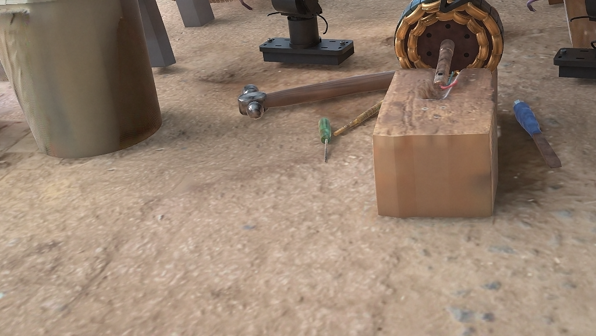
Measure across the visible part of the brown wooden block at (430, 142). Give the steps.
Actual span ≈ 16.6 cm
Opposite edges: (373, 143), (497, 142)
Span in the image = sqrt((497 - 373)^2 + (143 - 142)^2) = 124 px
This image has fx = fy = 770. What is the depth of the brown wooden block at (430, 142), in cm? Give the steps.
Depth = focal length * actual span / span in the image = 770 * 16.6 / 124 = 103.1 cm
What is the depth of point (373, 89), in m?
1.47
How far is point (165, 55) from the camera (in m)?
1.73
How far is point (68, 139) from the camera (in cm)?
135.2
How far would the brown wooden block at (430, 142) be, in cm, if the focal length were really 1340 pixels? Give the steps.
Depth = focal length * actual span / span in the image = 1340 * 16.6 / 124 = 179.4 cm
